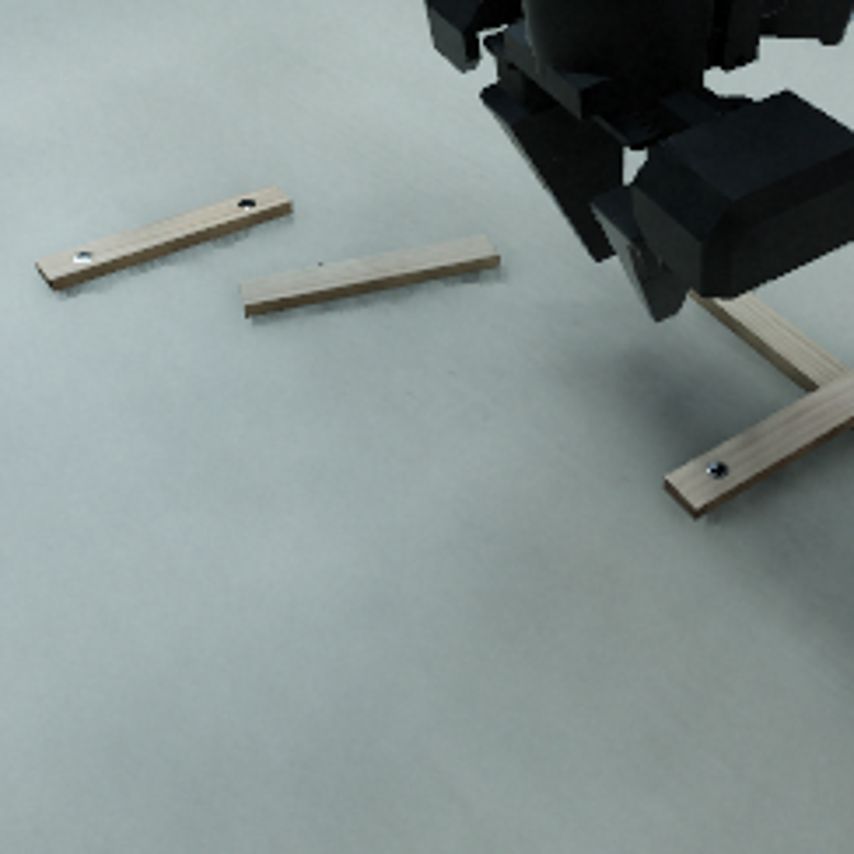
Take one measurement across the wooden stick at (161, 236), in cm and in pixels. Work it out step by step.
Actual size ≈ 10.9 cm
Edge pixels: (42, 276), (284, 196)
Apparent size = √((284 - 42)² + (276 - 196)²) = 255 px
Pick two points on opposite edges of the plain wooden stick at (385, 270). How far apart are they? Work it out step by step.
Actual size ≈ 11.0 cm
Edge pixels: (241, 299), (496, 248)
Apparent size = √((496 - 241)² + (299 - 248)²) = 260 px
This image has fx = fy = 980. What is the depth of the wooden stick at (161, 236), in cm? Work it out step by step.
Depth = focal length × actual size / apparent size = 980 × 10.9 / 255 = 41.9 cm
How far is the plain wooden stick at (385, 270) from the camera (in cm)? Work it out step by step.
Depth = focal length × actual size / apparent size = 980 × 11.0 / 260 = 41.5 cm
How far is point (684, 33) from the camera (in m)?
0.28
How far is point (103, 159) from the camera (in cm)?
48.4
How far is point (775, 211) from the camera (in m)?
0.25
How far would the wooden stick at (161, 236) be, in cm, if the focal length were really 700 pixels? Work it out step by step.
Depth = focal length × actual size / apparent size = 700 × 10.9 / 255 = 29.9 cm
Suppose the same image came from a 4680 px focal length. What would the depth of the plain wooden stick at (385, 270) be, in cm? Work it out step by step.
Depth = focal length × actual size / apparent size = 4680 × 11.0 / 260 = 198.0 cm
